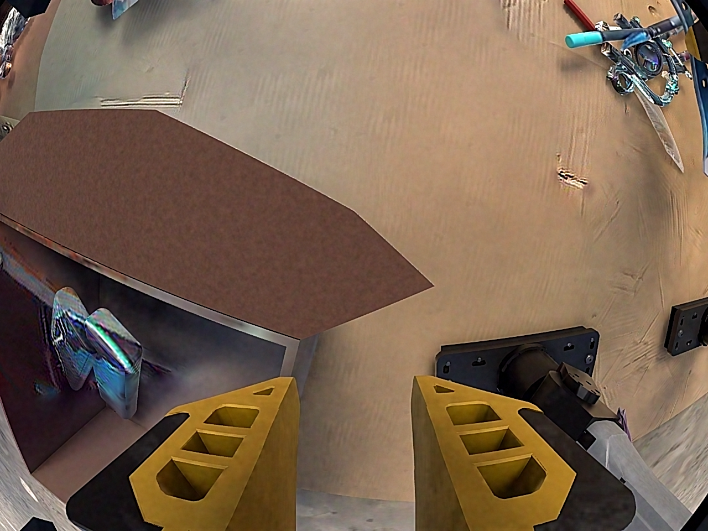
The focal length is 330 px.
Find the distance between the black ring located at <642, 69> and the camera.
about 0.236 metres

Find the distance between the spot at <491, 229> and the camera.
about 0.309 metres

Find the distance between the spot at <299, 141> and the camera.
about 0.303 metres

Find the distance between the spot at <546, 92> and the camera.
about 0.275 metres

Find the distance between the spot at <171, 138> and the camera.
about 0.122 metres

